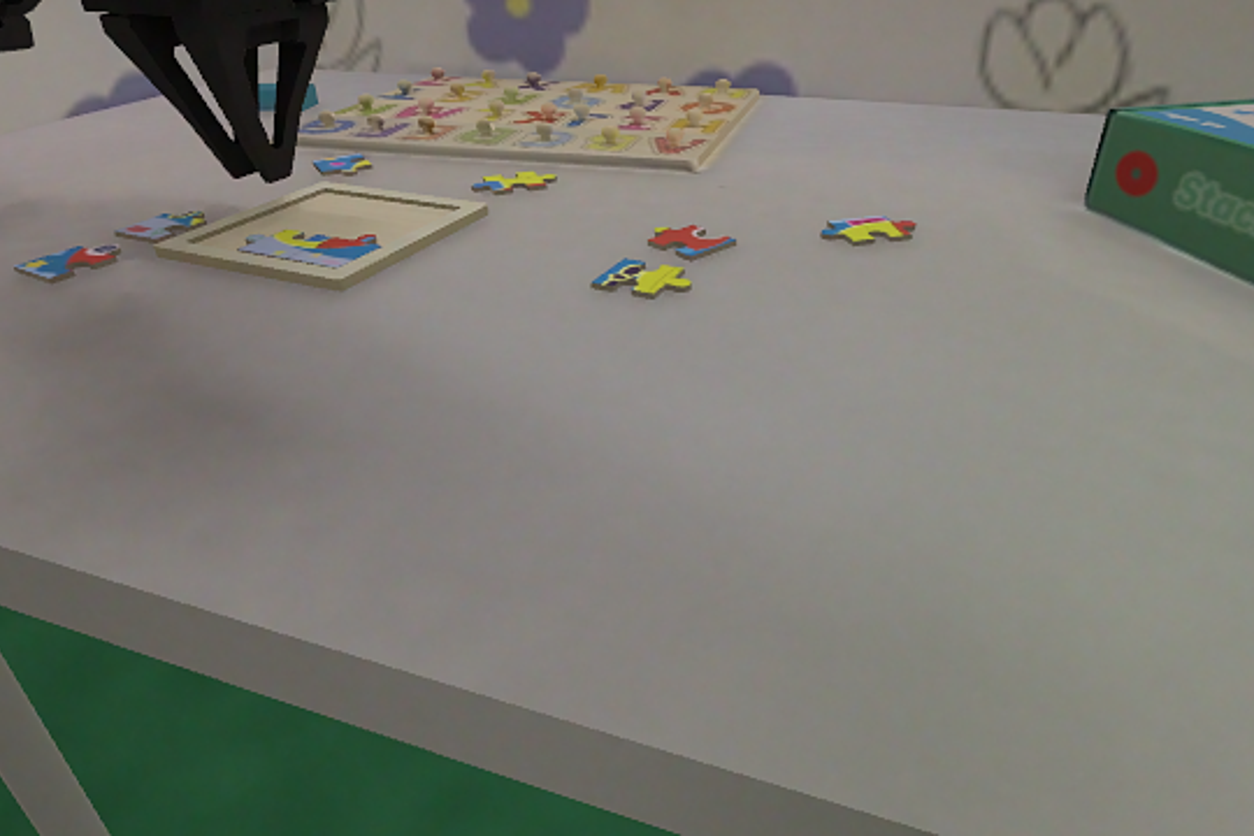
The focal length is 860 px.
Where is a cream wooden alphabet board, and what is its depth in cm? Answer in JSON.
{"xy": [516, 128], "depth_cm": 55.6}
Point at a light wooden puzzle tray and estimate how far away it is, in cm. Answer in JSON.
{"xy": [409, 233], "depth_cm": 39.0}
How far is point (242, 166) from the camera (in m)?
0.41
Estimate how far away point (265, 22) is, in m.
0.35
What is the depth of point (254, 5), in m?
0.35
